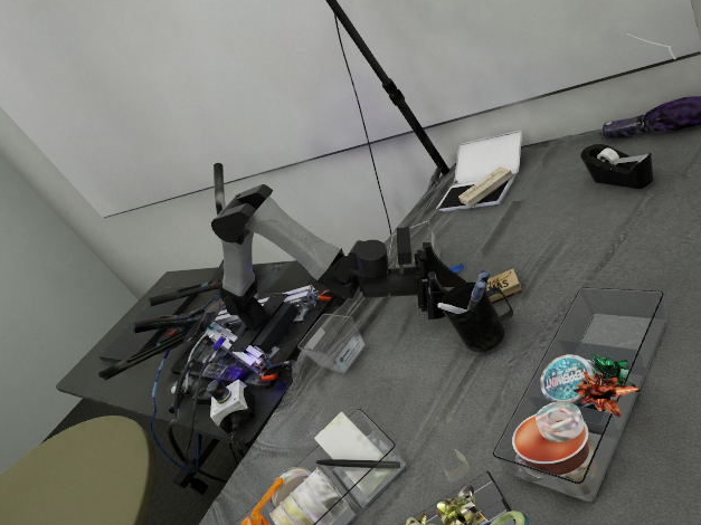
1. Please verify whether the lens is less than 4 meters from the spot at (x=87, y=32). (yes/no)
yes
2. What's the straight distance from the clear plastic holder near (x=331, y=333) over to the white ribbon spool near (x=302, y=492)?
approx. 0.43 meters
3. i need the depth for the clear plastic holder near (x=331, y=333)
approx. 1.27 meters
4. In three-dimensional space, how far apart are the wooden block near (x=488, y=185) and the spot at (x=252, y=43)?
approx. 0.89 meters
5. The wooden block near (x=488, y=185) closer than 2 meters to the lens? (yes/no)
yes
6. Is it the white ribbon spool near (x=302, y=492) or the spot at (x=252, y=43) that's farther from the camera?
the spot at (x=252, y=43)
7. Okay, the white rectangular block near (x=340, y=428) versus the spot at (x=220, y=28): which one's closer to the camera?
the white rectangular block near (x=340, y=428)
